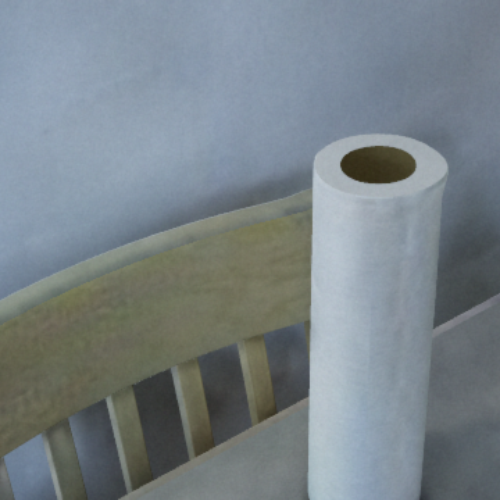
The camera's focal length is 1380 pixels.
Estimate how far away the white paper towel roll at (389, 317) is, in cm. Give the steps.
Real size ≈ 8.1 cm
Endpoints: (311, 316), (433, 318)
Size in pixels = √((433 - 311)² + (318 - 316)²) = 122 px
Distance = focal length · real size / size in pixels = 1380 · 8.1 / 122 = 91.6 cm
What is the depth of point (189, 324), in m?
1.09
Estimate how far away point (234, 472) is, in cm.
105.2
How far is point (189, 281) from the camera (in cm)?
107.7
